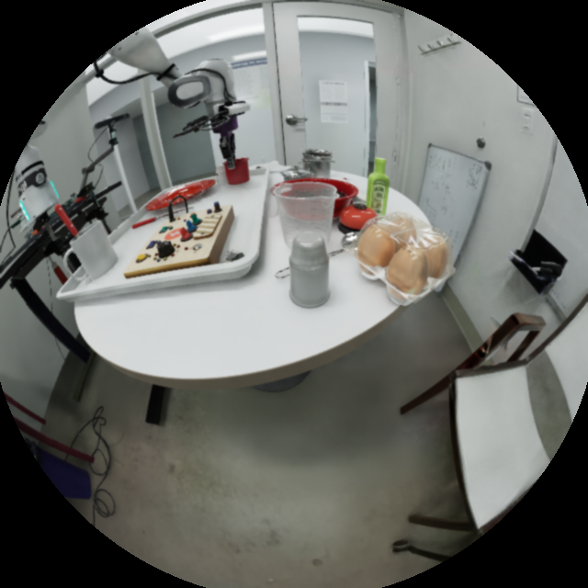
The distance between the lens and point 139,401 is 79.2 cm.
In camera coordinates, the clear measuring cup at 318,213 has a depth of 24.1 cm.
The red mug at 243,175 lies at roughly 60.0 cm from the camera.
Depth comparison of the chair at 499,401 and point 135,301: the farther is the chair at 499,401.
